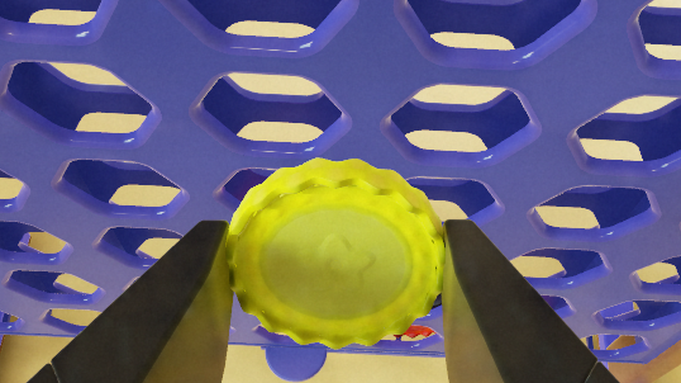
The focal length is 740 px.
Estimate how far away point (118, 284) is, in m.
0.213
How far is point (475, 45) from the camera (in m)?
0.391
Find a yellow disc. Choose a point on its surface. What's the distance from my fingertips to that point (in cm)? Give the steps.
Where the fingertips would meet: at (331, 248), depth ≈ 11.1 cm
Yellow disc: at (353, 259), depth ≈ 10.6 cm
Ahead = object depth - fingertip depth = 10.6 - 11.1 = -0.5 cm
Right of the fingertips ≈ 0.3 cm
Down from the fingertips ≈ 0.1 cm
Distance = sqrt(ahead^2 + right^2 + down^2) = sqrt((-0.5)^2 + 0.3^2 + 0.1^2) = 0.6 cm
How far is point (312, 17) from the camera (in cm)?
12.9
